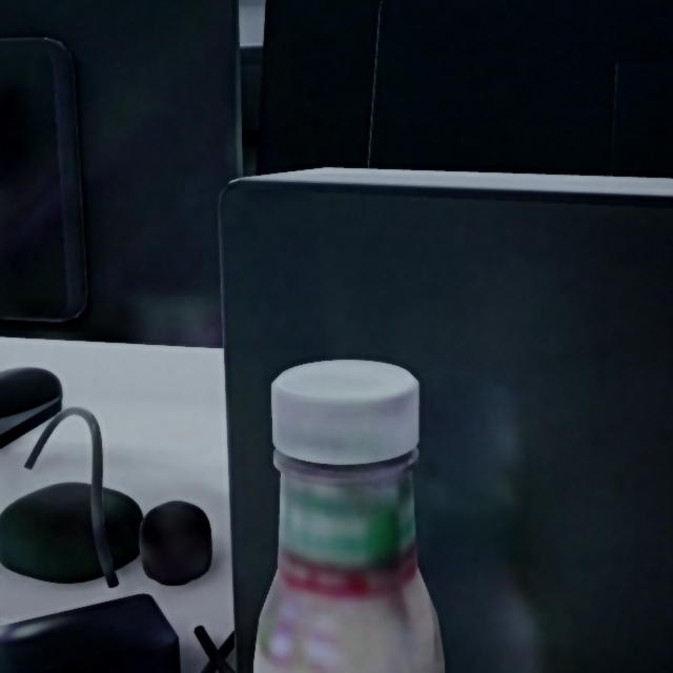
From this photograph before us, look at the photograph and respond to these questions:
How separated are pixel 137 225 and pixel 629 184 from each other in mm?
509

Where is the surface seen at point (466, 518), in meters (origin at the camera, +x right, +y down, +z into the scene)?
(0.050, 0.070, 0.377)

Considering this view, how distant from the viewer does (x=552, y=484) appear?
0.35 m

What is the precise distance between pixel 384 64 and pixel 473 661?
369 mm

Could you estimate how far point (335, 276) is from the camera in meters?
0.39

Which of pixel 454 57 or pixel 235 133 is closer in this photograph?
pixel 454 57

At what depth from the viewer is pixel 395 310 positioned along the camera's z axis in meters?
0.37

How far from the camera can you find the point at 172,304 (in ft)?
2.61

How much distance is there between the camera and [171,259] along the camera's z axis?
2.583 feet

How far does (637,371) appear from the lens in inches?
13.02

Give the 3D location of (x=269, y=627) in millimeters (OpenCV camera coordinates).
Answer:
(-19, 82, 280)

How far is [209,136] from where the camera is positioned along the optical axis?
0.76m

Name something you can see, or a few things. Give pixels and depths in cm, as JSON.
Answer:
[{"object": "small black rounded gadget", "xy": [188, 530], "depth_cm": 56.5}]

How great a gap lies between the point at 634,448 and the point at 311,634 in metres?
0.14

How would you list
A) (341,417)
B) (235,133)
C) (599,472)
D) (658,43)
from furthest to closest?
(235,133) > (658,43) > (599,472) > (341,417)

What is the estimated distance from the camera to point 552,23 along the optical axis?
20.70 inches

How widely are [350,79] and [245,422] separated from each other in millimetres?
306

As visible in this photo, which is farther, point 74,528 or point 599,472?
point 74,528
